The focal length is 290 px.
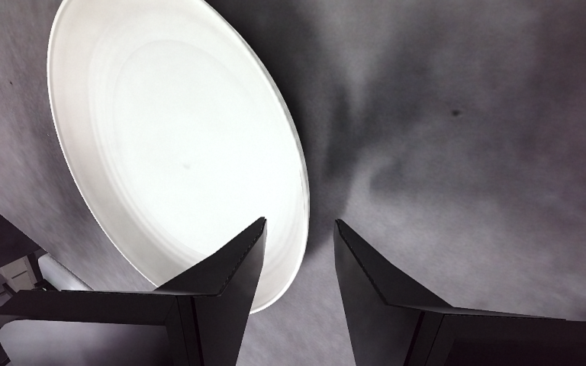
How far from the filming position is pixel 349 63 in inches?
4.70

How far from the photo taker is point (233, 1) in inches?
5.26

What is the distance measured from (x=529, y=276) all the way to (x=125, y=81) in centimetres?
23.7

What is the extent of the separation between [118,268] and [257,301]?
219 millimetres

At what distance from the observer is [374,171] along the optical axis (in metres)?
0.13

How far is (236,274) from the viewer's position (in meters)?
0.08

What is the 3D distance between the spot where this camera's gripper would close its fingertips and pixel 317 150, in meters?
0.04

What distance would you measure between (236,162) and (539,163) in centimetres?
13.4

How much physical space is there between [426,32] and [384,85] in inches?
0.88

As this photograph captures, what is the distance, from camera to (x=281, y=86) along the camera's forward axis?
138 mm

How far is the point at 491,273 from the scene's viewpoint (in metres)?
0.12

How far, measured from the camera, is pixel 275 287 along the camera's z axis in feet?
0.53

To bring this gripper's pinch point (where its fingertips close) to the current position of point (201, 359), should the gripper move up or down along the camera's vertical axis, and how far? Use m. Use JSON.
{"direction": "down", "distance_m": 0.019}

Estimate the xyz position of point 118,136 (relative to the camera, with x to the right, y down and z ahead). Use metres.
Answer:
(-0.127, -0.034, 0.210)

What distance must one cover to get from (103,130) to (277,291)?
173 millimetres

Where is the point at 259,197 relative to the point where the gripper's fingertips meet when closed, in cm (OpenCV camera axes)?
(-2.2, -1.3, 3.6)

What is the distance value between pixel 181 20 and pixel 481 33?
13.0 cm

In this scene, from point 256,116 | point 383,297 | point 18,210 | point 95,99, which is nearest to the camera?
point 383,297

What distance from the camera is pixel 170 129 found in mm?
180

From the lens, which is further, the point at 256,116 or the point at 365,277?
the point at 256,116

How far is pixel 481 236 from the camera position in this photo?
12.0 cm

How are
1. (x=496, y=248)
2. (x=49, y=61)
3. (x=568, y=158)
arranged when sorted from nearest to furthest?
(x=568, y=158) → (x=496, y=248) → (x=49, y=61)

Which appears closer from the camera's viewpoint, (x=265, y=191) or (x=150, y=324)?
(x=150, y=324)

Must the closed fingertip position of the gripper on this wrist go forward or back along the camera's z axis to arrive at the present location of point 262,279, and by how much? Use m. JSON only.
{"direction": "forward", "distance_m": 0.049}

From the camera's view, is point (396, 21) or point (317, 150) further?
point (317, 150)

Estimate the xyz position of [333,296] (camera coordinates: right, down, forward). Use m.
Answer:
(0.025, 0.069, 0.173)

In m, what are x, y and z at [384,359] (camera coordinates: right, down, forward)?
(0.023, 0.044, 0.072)
